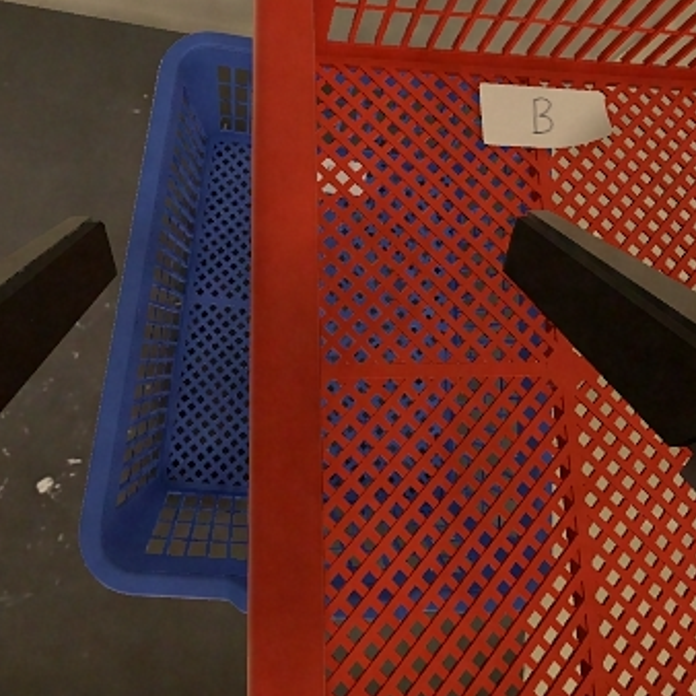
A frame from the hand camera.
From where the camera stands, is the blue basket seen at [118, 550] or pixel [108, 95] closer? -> That would be the blue basket seen at [118, 550].
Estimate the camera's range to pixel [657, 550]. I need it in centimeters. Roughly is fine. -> About 20 cm from the camera.
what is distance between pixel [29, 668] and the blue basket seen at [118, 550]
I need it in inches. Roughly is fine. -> That's roughly 6 in.
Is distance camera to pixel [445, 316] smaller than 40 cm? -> Yes
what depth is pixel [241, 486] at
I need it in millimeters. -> Somewhere near 318 mm.
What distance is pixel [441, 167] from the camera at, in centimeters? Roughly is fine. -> Roughly 18 cm from the viewpoint.
